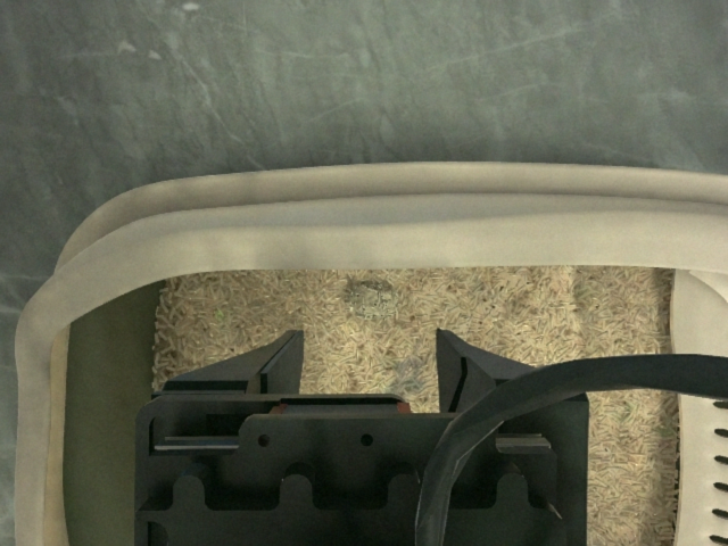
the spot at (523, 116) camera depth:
27.1 cm
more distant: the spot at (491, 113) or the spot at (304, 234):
the spot at (491, 113)
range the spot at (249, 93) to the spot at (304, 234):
14.1 cm
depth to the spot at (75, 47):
26.7 cm
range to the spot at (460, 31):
26.6 cm
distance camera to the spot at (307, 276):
27.3 cm
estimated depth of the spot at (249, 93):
26.9 cm
